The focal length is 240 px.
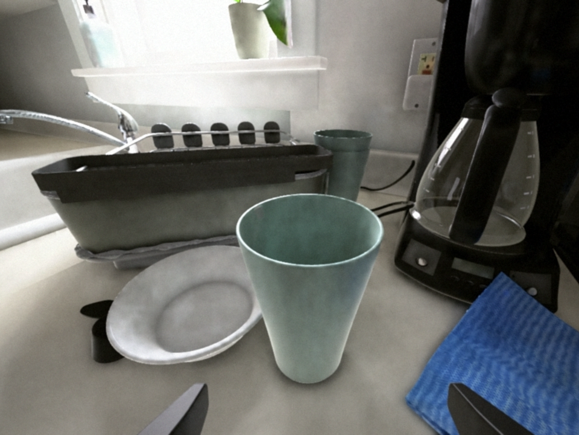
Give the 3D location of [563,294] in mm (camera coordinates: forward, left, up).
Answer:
(242, -311, -87)

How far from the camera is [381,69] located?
1.523 ft

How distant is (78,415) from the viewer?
0.176 meters

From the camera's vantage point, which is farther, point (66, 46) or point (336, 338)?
point (66, 46)

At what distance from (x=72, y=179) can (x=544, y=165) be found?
52.1 centimetres

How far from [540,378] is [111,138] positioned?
958 mm

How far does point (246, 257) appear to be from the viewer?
0.420ft

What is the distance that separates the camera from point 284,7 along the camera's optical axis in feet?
1.552

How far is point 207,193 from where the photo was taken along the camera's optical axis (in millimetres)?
270

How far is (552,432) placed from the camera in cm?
14.1

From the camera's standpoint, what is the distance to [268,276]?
12.0 centimetres

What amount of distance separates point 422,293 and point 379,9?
504 millimetres

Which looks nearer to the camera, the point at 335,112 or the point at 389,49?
the point at 389,49

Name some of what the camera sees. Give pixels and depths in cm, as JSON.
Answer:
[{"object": "light green cup", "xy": [307, 246], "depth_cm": 20.0}, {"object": "soap bottle", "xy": [105, 45], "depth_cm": 81.6}, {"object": "potted plant", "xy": [251, 40], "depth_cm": 55.6}, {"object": "glass coffee carafe", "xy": [455, 188], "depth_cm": 25.5}, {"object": "dish rack", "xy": [164, 168], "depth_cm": 24.4}, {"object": "white bowl", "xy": [202, 324], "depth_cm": 23.0}]

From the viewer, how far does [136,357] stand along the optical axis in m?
0.169

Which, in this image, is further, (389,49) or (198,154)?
(389,49)

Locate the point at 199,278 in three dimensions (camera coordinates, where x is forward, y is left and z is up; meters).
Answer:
(0.277, 0.099, -0.069)

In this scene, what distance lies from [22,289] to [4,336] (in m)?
0.073
